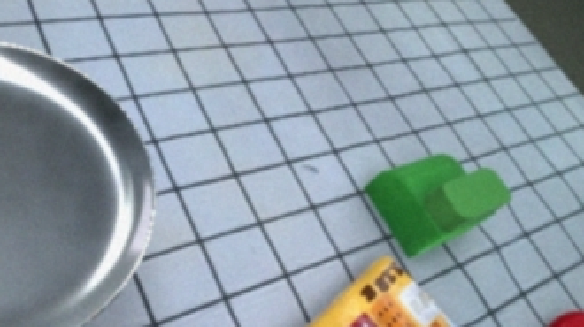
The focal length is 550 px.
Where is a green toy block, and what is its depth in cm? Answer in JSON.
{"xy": [459, 202], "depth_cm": 36.4}
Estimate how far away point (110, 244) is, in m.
0.226
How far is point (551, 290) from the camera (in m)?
0.434
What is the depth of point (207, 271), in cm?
33.5
